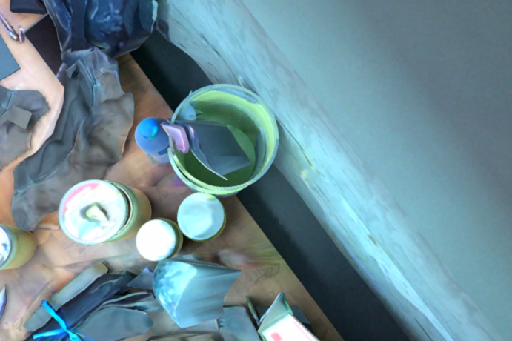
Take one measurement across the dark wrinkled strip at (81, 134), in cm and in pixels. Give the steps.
Real span: about 33.7 cm
Endpoints: (32, 230), (117, 67)
Span in pixels = sqrt((117 - 32)^2 + (230 - 67)^2) = 184 px
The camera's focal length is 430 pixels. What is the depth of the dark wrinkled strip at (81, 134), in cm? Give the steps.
Distance from the camera = focal length * real span / span in pixels = 430 * 33.7 / 184 = 78.8 cm
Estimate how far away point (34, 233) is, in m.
0.819
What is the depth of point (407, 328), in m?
0.863
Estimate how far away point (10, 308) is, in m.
0.800
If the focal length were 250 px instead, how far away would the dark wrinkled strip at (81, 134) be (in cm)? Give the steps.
Distance from the camera = focal length * real span / span in pixels = 250 * 33.7 / 184 = 45.8 cm
